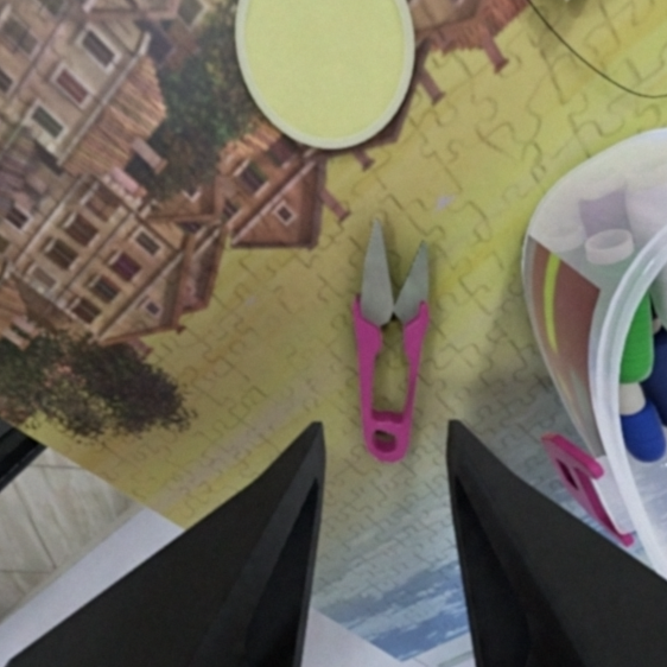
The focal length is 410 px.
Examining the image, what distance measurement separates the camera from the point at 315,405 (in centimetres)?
17.1

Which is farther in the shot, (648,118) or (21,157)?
(21,157)

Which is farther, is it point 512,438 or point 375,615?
point 375,615

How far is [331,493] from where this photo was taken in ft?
0.631

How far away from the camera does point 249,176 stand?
0.446 ft

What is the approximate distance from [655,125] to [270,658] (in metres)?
0.170

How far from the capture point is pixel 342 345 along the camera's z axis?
0.158 meters

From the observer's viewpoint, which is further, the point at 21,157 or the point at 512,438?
the point at 512,438

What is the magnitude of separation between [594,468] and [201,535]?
0.085m

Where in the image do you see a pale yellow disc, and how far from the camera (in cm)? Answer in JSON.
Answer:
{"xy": [296, 6], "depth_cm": 11.2}

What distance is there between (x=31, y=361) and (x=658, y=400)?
9.34 inches

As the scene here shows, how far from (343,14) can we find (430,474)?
0.168 meters

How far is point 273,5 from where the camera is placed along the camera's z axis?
0.369ft

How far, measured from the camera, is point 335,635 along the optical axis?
354 mm

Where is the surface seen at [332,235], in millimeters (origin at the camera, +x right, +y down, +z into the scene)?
(4, -31, 140)

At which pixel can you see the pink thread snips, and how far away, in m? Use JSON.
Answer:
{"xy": [379, 290], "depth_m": 0.139}

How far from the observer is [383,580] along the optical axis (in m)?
0.218

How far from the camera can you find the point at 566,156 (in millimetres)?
118

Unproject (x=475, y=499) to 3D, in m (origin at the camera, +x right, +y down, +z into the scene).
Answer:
(0.031, 0.034, 0.079)
